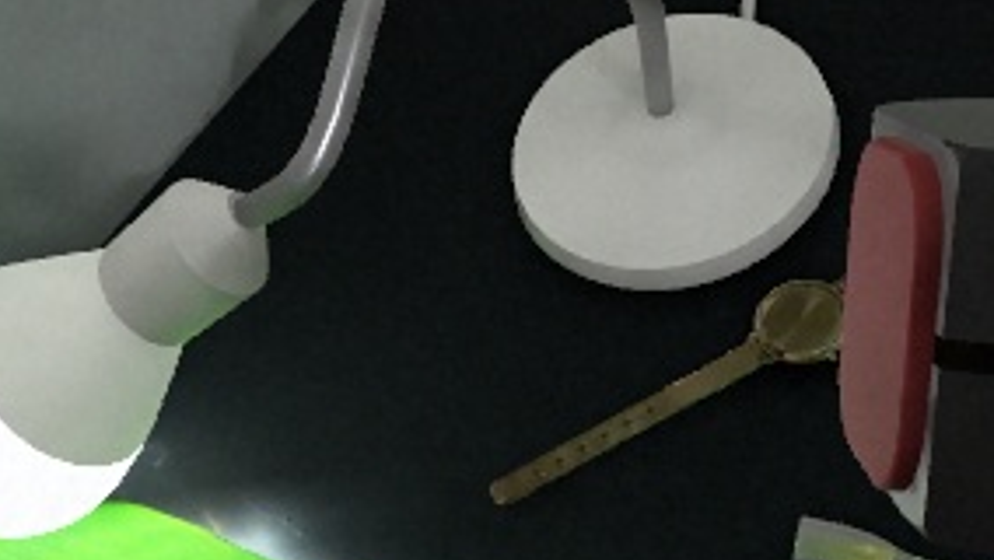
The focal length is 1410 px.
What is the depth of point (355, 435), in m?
0.521
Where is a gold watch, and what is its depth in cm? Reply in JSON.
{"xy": [799, 337], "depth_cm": 47.3}
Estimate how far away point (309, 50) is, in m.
0.620
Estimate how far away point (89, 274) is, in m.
0.415
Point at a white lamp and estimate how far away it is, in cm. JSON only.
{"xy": [628, 155], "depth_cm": 50.9}
